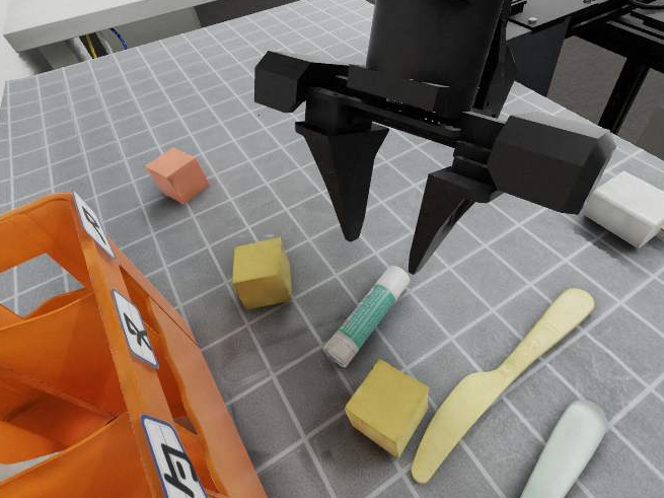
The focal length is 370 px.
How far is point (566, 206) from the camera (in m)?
0.142
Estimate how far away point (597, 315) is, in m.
0.264
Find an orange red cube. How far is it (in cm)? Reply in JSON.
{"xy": [180, 171], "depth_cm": 35.5}
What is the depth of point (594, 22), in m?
0.509
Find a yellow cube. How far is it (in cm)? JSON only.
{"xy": [387, 404], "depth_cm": 20.4}
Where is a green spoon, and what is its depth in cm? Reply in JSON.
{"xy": [543, 492], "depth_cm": 19.3}
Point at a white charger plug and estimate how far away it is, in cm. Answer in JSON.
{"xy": [646, 217], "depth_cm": 27.9}
